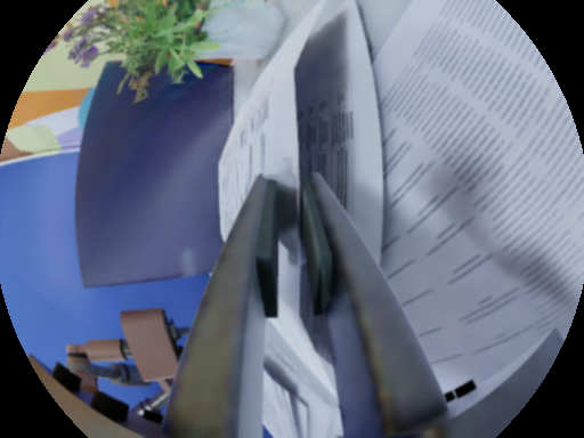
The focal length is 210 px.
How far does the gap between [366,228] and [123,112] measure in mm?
362

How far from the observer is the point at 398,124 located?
0.089 metres

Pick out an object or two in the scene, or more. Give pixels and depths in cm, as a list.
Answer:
- white sheet [281, 400]: 20.5 cm
- potted plant [216, 32]: 14.0 cm

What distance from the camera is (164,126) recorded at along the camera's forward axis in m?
0.252

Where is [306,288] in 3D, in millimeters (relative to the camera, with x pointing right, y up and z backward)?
(11, -55, -156)

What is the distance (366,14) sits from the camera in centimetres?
8.8

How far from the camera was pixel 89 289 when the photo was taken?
417 millimetres

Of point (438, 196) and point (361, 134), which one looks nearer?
point (438, 196)

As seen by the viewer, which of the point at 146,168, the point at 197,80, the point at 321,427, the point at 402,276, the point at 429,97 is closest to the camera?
the point at 429,97

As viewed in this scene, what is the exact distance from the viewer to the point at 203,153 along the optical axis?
28.6 centimetres

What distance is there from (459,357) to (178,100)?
42.8 cm

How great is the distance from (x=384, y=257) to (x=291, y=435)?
33.9 centimetres

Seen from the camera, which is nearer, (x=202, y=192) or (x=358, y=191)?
(x=358, y=191)

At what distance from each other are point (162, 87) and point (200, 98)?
2.88 inches

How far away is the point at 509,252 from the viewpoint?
4.9 cm

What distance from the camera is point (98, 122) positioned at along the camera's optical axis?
189 millimetres

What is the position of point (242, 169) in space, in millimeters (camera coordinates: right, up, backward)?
(-34, 34, -135)

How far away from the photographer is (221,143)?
11.94 inches
